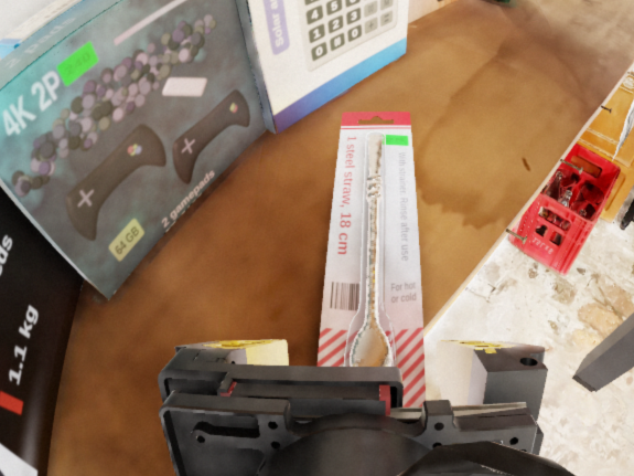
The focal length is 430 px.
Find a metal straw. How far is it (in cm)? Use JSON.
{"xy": [391, 319], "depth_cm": 23.5}
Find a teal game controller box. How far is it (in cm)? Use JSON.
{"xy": [159, 105], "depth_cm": 21.7}
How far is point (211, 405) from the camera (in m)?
0.099
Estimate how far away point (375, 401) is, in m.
0.105
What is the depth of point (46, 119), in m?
0.156
